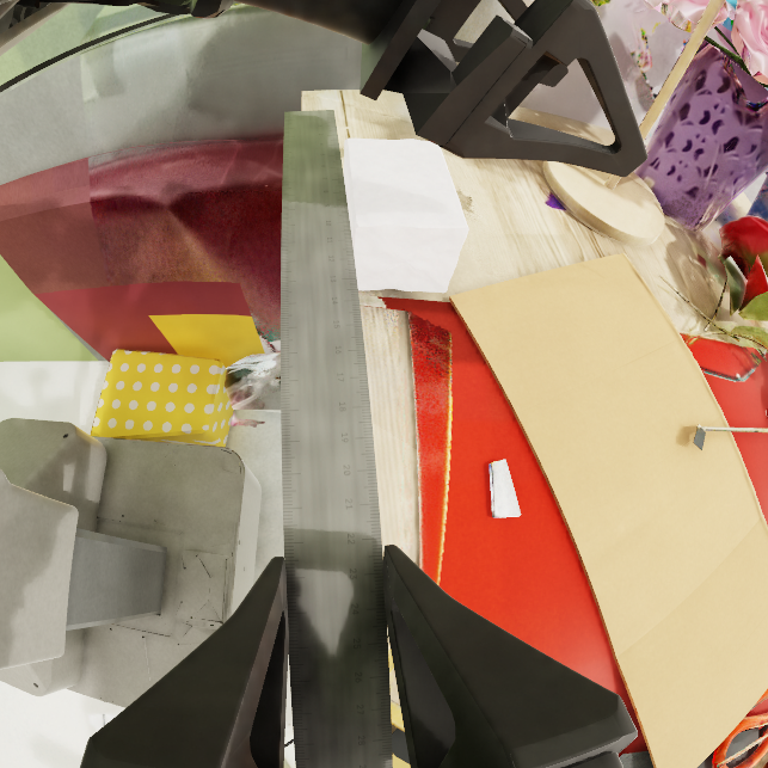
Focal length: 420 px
Can you tell me the distance from the gripper's fingers to the red artificial roses at column 755, row 238? [mm]
Answer:
About 438 millimeters straight-line.
